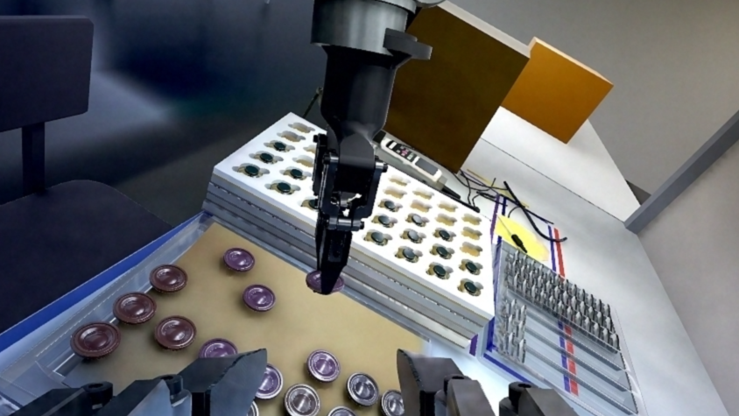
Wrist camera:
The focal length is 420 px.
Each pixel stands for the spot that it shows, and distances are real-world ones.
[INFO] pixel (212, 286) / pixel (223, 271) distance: 26 mm
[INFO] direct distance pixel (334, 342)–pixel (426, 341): 121 mm
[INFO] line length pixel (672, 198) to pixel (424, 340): 1151 mm
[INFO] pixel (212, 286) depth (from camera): 407 mm
